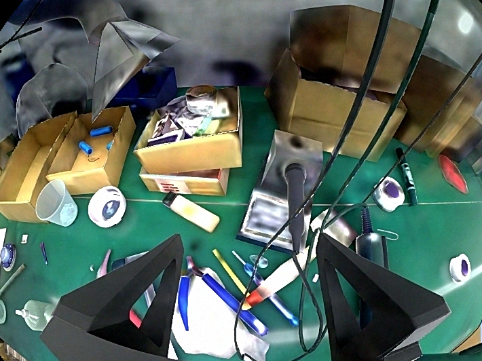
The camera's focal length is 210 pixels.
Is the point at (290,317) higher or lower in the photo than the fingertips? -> Lower
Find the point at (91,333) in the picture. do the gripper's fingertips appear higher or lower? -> Higher
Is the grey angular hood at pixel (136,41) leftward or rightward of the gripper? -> left
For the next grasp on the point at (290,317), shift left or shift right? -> right
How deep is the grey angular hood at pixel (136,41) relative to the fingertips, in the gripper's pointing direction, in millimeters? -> 166
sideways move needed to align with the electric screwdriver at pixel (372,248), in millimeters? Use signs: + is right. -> +167
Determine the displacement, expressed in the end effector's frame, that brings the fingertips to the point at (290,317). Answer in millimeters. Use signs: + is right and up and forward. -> [+50, -161, +29]
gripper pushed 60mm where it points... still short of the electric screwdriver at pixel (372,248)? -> Yep
